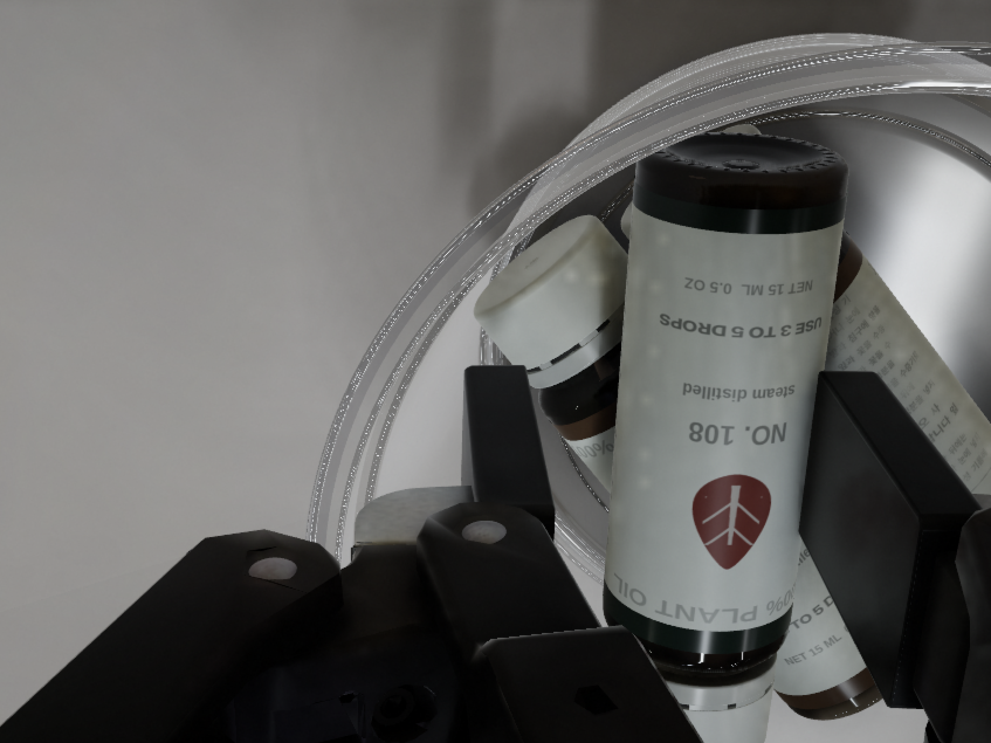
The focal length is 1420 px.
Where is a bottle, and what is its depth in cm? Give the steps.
Location: (728, 370)
Edge pixels: (616, 408), (810, 432)
Size in pixels = sqrt((810 - 616)^2 + (432 - 408)^2) = 195 px
True size ≈ 2.3 cm
Distance = focal length * true size / size in pixels = 1420 * 2.3 / 195 = 16.7 cm
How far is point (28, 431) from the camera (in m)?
0.236
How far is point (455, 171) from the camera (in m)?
0.207
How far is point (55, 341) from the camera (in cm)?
22.8
